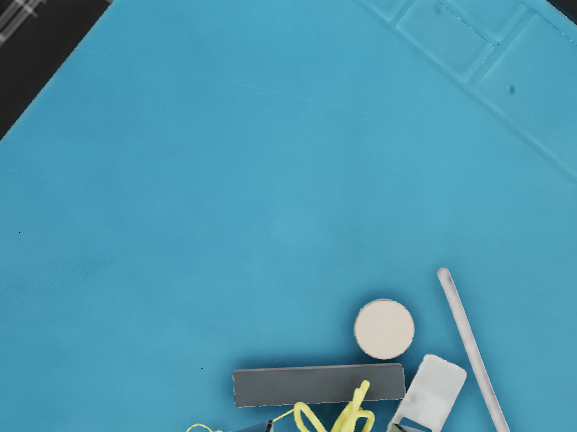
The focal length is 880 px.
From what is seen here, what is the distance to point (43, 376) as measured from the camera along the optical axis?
260 mm

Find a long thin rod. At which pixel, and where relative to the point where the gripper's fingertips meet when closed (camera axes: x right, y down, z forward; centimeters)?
(449, 287), offset (3.5, -3.6, 2.6)

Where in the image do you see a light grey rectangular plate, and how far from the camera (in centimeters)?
(445, 378), 25.5 centimeters

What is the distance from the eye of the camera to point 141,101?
257mm

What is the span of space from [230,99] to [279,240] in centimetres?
4.4

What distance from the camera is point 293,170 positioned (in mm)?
257

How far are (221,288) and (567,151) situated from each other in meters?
0.109

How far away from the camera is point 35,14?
26.0 centimetres

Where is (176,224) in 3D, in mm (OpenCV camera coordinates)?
(-33, 2, 258)

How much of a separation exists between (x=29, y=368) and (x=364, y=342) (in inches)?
3.91

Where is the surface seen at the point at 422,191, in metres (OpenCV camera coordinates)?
(0.039, -0.007, 0.257)

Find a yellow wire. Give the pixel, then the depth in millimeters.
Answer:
(348,419), 250 millimeters

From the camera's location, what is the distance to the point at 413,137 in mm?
256

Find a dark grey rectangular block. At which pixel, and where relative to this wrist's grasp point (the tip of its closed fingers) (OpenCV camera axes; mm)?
(271, 379), offset (-16, -10, 26)

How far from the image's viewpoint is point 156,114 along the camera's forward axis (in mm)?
257

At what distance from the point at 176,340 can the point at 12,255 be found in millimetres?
55

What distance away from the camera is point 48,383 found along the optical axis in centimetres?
26.0

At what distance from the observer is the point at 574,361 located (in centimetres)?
25.7
